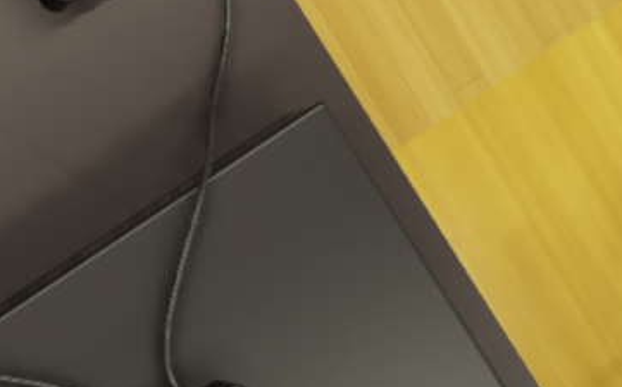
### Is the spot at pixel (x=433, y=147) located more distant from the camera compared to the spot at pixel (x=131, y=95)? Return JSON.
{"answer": true}

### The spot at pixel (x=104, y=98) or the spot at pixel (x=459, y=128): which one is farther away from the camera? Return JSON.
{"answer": "spot at pixel (x=459, y=128)"}

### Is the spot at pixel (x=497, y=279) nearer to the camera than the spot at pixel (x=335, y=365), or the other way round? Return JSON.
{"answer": "spot at pixel (x=335, y=365)"}

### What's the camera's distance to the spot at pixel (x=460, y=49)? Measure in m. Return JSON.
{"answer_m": 2.06}

